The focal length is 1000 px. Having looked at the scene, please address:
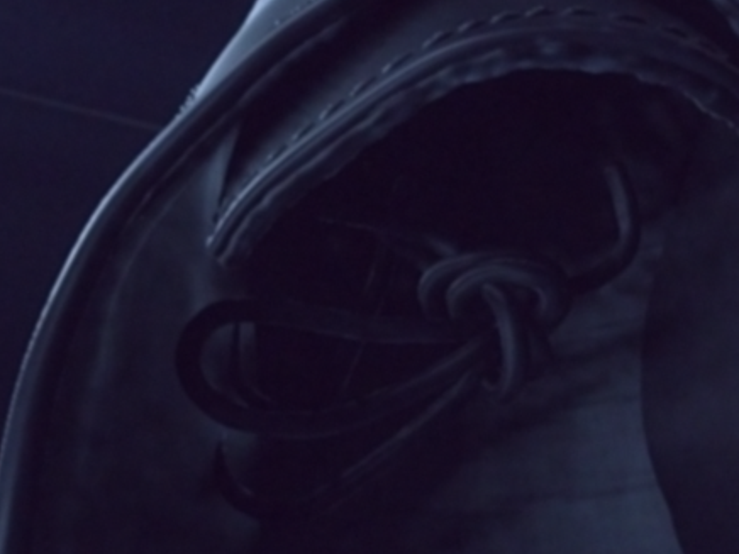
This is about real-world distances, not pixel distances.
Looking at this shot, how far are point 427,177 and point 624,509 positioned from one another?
76 mm

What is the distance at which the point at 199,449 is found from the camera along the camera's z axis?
125mm

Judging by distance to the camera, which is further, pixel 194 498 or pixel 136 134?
pixel 136 134

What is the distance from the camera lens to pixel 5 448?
0.261 ft

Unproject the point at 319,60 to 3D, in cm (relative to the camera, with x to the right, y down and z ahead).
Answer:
(-0.4, -2.0, 9.4)

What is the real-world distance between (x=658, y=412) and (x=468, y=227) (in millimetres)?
53

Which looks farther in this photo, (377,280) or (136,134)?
(136,134)

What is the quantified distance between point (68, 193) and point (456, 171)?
4.747 ft

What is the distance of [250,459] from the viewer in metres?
0.145

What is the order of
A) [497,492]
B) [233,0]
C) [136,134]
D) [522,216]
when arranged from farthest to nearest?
[233,0], [136,134], [522,216], [497,492]

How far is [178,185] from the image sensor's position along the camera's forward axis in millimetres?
87

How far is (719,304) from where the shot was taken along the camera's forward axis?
0.137m

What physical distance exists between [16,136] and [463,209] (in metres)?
1.446

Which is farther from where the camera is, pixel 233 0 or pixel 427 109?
pixel 233 0

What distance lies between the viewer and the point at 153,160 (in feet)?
0.268

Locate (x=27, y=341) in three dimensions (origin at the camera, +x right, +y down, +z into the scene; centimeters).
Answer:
(-49.9, 9.6, 152.3)

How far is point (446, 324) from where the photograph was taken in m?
0.104

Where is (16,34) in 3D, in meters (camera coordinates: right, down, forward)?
(-0.530, -0.365, 1.589)

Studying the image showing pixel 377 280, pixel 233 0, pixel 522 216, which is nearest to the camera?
pixel 377 280

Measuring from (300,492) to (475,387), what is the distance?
0.150 ft

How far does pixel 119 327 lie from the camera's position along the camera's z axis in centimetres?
10.2

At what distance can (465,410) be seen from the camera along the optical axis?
0.151m

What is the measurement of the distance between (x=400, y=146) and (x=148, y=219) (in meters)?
0.107
